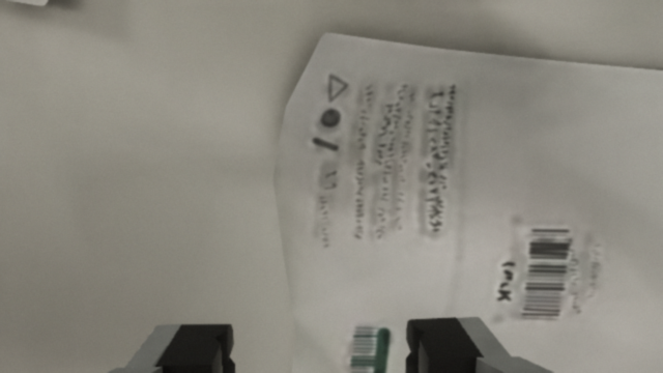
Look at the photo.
How do I reposition the tool tip sideways and up or down so it's aimed at point (189, 222)?
1) 0.047 meters right / 0.011 meters up 2) 0.047 meters left / 0.011 meters up
2)
Say whether point (4, 57) is less than 0.25 meters from the pincer tips.
1) Yes 2) No
1)
Distance and direction, both horizontal and vertical, from the gripper's aim to point (616, 355)?
1) 0.105 meters left / 0.034 meters down 2) 0.105 meters right / 0.034 meters up 3) 0.105 meters right / 0.034 meters down 4) 0.105 meters left / 0.034 meters up
3)
How deep is point (616, 355) relative to the fingertips, in the gripper's pointing direction?
1) 0.031 meters 2) 0.077 meters 3) 0.049 meters
3)
Guess how far point (189, 222) is from the lens.
1) 0.153 meters 2) 0.102 meters
1)
